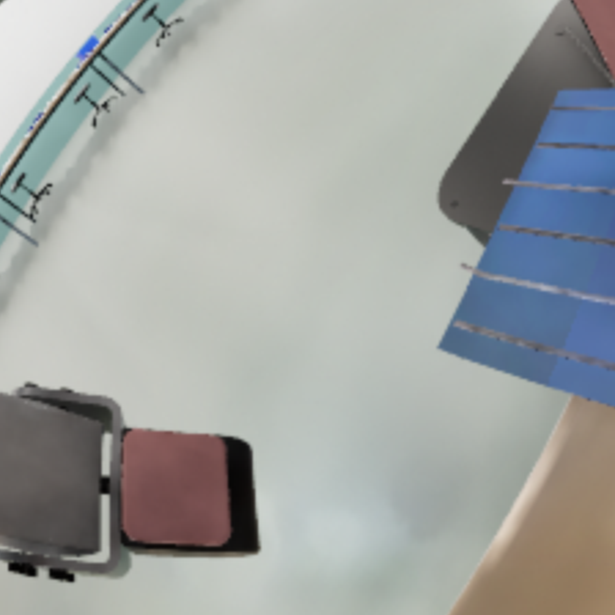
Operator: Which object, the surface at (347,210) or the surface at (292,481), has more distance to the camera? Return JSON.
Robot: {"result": "surface at (347,210)"}
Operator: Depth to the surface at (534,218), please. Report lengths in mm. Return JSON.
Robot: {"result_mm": 151}
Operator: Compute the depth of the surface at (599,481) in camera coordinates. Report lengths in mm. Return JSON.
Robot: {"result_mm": 107}
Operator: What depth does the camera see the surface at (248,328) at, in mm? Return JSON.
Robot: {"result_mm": 1662}
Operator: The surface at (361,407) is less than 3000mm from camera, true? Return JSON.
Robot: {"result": true}
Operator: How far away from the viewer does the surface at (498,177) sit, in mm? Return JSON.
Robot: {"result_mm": 661}
